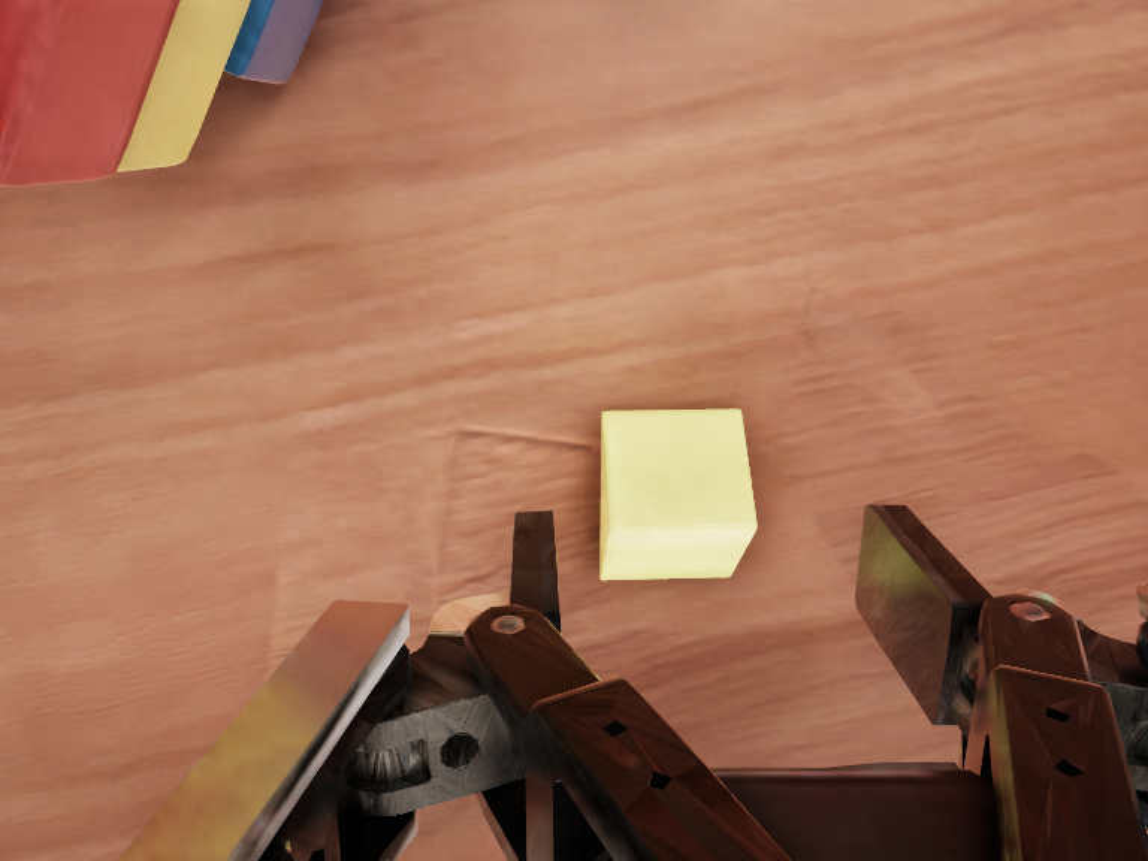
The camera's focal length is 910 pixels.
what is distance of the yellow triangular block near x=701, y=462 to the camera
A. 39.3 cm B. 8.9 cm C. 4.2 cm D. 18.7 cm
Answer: D
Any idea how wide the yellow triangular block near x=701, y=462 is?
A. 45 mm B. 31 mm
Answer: B
